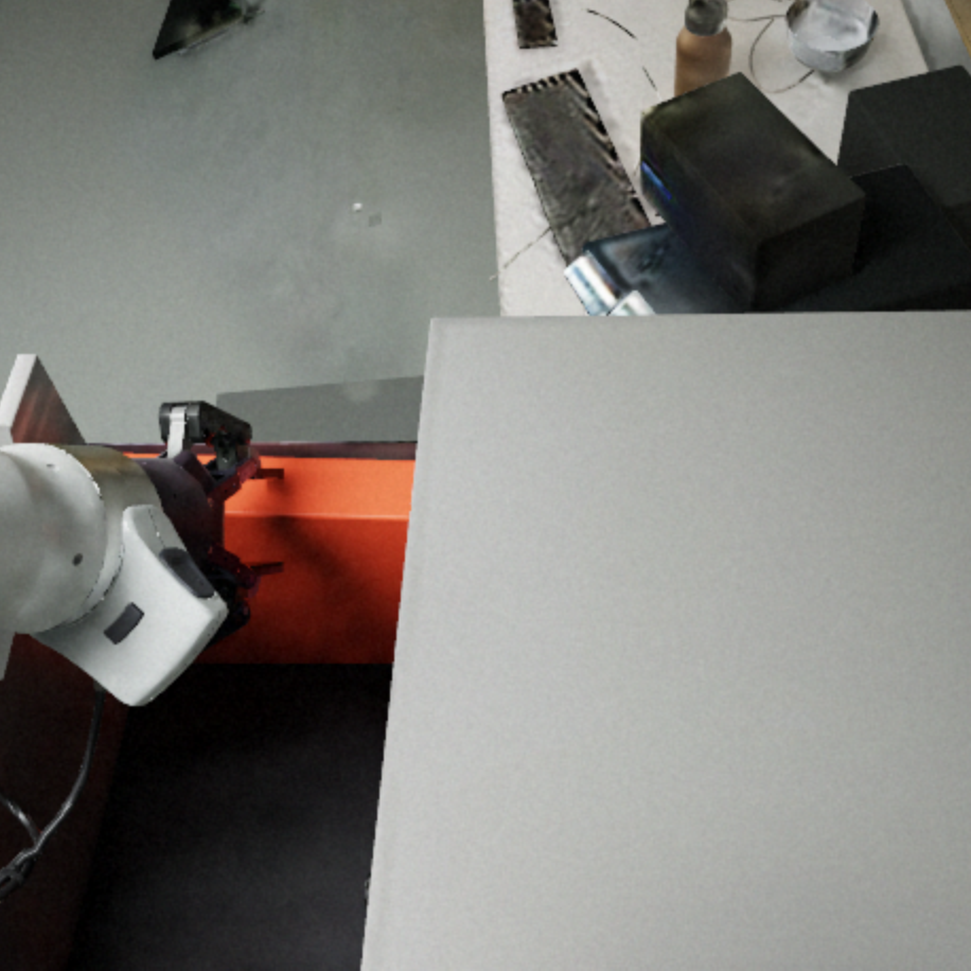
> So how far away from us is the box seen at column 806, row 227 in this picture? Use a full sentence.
The camera is separated from the box seen at column 806, row 227 by 1.27 metres.
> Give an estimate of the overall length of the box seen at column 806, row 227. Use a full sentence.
The estimate for the length of the box seen at column 806, row 227 is 0.26 metres.
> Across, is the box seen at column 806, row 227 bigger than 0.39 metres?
no
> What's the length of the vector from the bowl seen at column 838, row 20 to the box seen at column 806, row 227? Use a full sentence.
The estimated distance from the box seen at column 806, row 227 to the bowl seen at column 838, row 20 is 1.12 metres.
